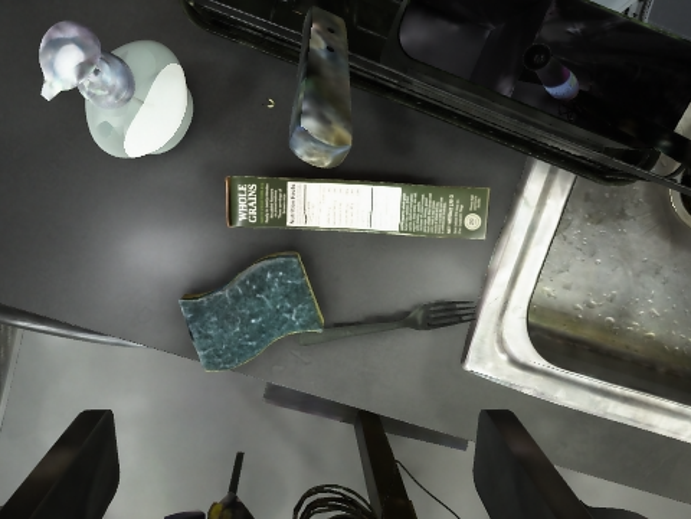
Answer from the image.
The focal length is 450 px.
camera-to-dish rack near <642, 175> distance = 28.8 centimetres
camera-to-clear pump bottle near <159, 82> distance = 28.8 centimetres
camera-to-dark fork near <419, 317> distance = 41.2 centimetres
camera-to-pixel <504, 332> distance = 42.2 centimetres
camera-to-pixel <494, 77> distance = 28.2 centimetres
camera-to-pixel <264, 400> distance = 125.4 centimetres
